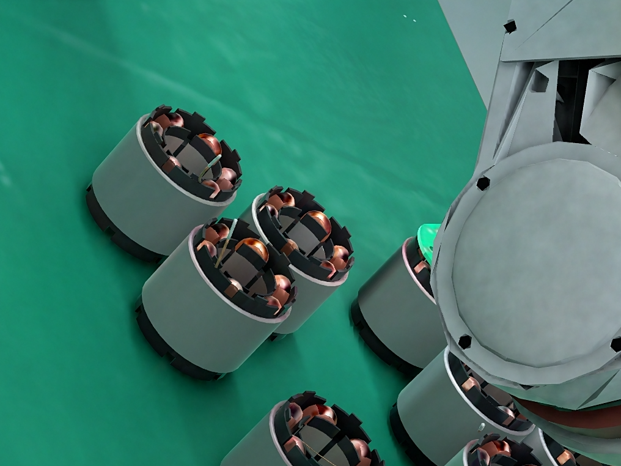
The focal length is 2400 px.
Is the stator near (211, 292) out past 2 metres from the camera? Return JSON.
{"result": false}

Which object, the spot at pixel (357, 390) or the spot at pixel (412, 139), has more distance to the camera? Return JSON.
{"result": "spot at pixel (412, 139)"}

What distance is there between the stator near (211, 292) and the spot at pixel (412, 139) (metres)? Return JSON.
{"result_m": 0.293}

Distance to the spot at pixel (91, 342) exceeds distance to the spot at pixel (582, 269) by how much (metres)? Return JSON.
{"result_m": 0.235}

What depth would a depth sensor at the camera report for the spot at pixel (411, 206) (metres)? Return JSON.
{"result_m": 1.036}

What's the depth of the spot at pixel (273, 243) in this frame (metres)? Return JSON.
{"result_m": 0.855}

